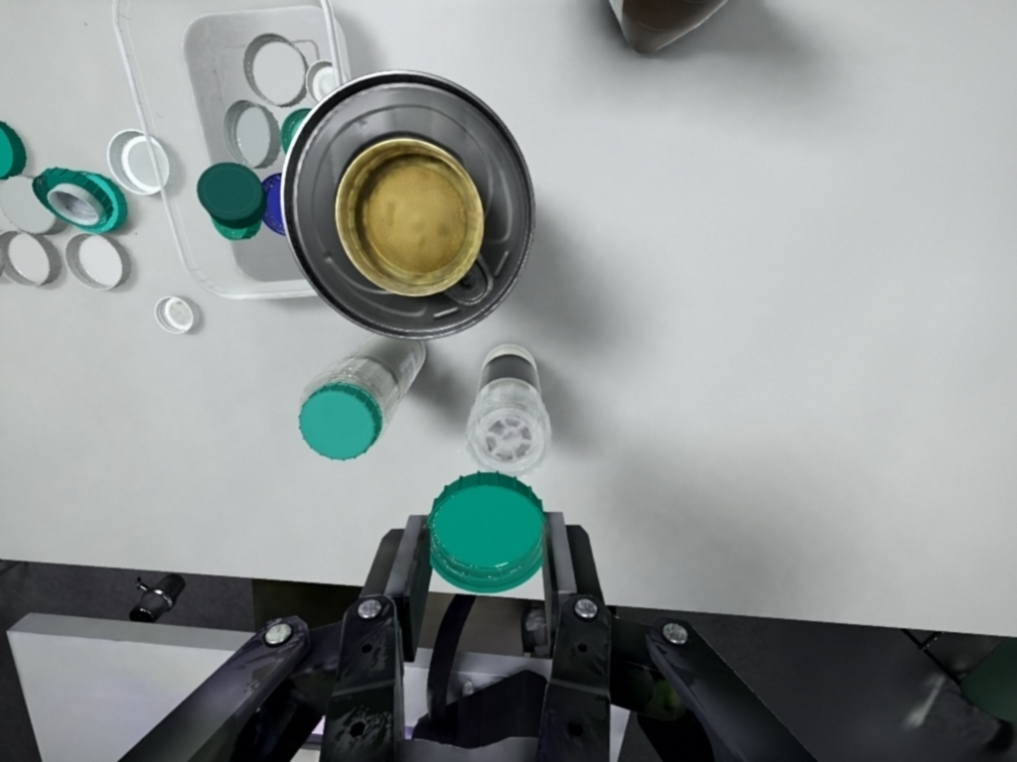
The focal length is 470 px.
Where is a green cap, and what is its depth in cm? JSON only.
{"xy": [241, 200], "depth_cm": 30.4}
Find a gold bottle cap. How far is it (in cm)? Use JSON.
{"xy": [419, 224], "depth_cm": 13.9}
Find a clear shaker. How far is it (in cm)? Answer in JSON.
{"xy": [514, 439], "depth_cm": 24.9}
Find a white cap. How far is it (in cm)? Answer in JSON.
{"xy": [269, 63], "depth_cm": 30.8}
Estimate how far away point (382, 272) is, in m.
0.143
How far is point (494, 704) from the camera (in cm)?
42.3
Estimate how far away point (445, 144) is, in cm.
13.7
